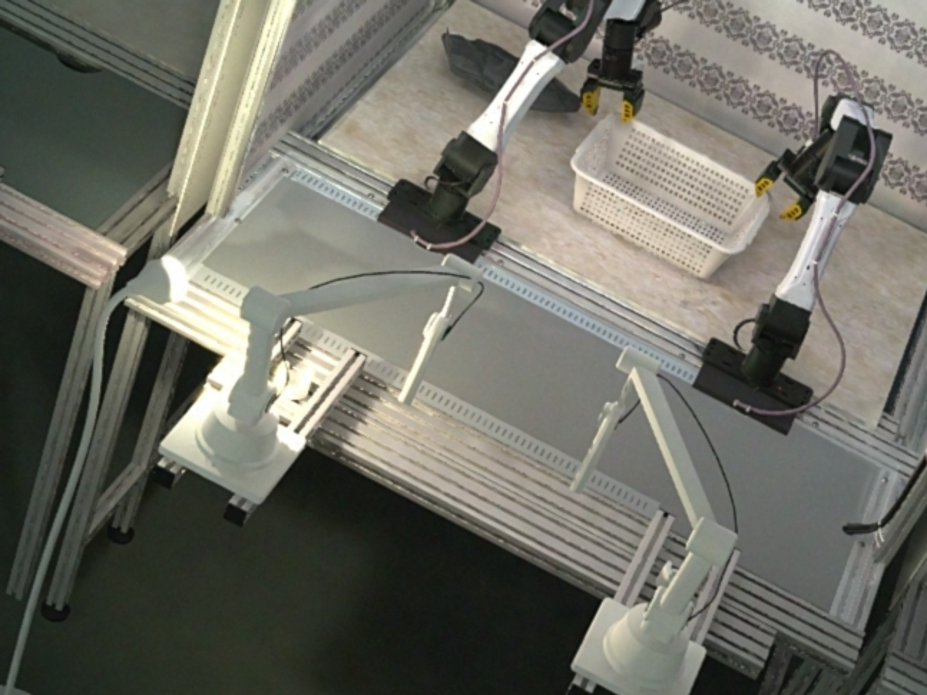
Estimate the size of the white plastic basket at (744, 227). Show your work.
Actual size ≈ 35.5 cm
Opposite edges: (576, 149), (750, 243)
Apparent size = √((750 - 576)² + (243 - 149)²) = 198 px
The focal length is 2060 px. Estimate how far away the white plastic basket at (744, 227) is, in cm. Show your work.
Depth = focal length · actual size / apparent size = 2060 · 35.5 / 198 = 369.3 cm
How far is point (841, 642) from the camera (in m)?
3.14
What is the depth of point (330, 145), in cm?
362.7
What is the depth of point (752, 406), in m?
3.47
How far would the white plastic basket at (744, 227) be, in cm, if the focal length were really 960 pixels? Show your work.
Depth = focal length · actual size / apparent size = 960 · 35.5 / 198 = 172.1 cm
